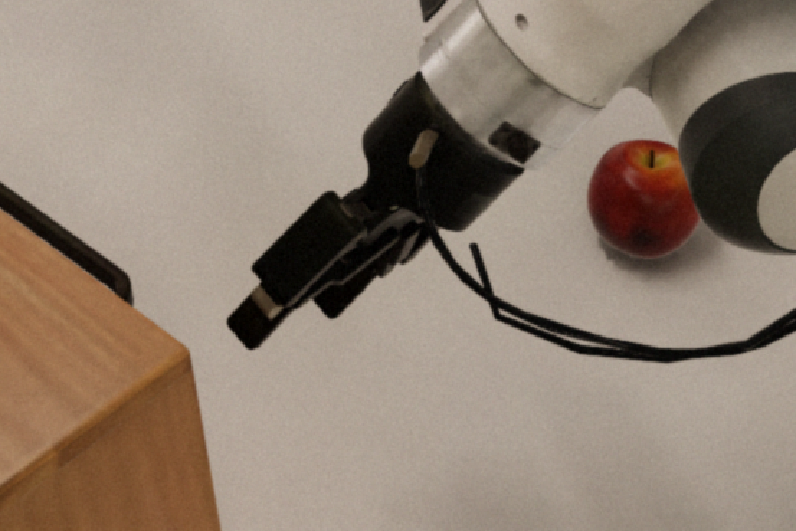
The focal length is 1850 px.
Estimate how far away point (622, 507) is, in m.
1.171
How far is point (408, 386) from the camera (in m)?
1.258
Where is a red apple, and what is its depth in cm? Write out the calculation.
Pixel: (641, 174)
Endpoints: (619, 142), (658, 257)
Size in the image = √((658 − 619)² + (257 − 142)²) = 121 px
True size ≈ 8.6 cm
Distance = focal length × true size ÷ size in the image = 1850 × 8.6 ÷ 121 = 131.5 cm
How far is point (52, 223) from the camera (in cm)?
98.2
